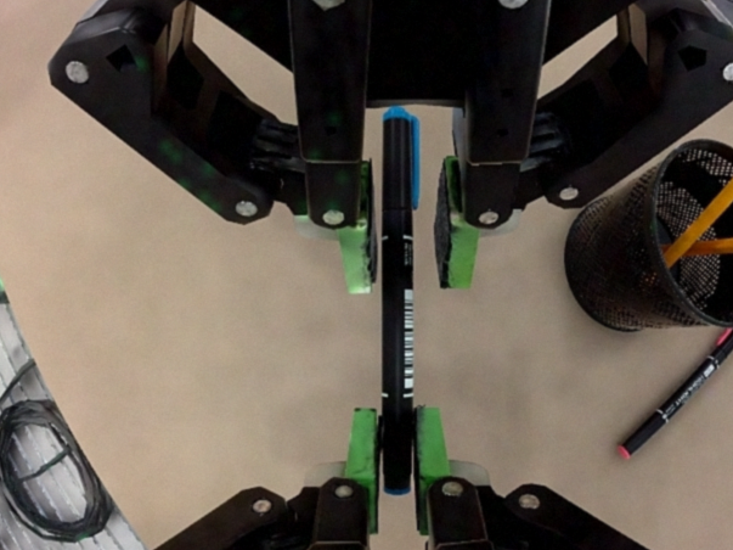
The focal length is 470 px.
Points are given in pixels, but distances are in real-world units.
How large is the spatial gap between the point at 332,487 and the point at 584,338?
7.67 inches

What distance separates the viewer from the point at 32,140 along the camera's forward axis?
0.920ft

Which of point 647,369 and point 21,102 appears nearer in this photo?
point 647,369

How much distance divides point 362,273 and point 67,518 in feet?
1.58

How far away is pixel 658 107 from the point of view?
0.241 ft

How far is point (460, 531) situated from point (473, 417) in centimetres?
16.2

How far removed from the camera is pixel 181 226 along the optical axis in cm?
26.5

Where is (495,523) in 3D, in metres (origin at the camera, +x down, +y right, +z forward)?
(0.058, 0.030, 0.095)

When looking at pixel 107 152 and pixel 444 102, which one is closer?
pixel 444 102

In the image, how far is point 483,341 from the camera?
0.25m

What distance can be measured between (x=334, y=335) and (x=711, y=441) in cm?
25.5

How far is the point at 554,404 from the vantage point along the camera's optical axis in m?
0.24

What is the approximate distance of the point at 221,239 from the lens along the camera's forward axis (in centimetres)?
26.2

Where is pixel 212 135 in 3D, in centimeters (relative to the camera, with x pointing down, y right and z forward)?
(-3.3, -3.6, 10.3)

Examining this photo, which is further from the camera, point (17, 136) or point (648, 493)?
point (17, 136)

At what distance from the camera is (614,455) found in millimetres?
236

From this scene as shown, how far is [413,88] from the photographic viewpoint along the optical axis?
0.256 feet
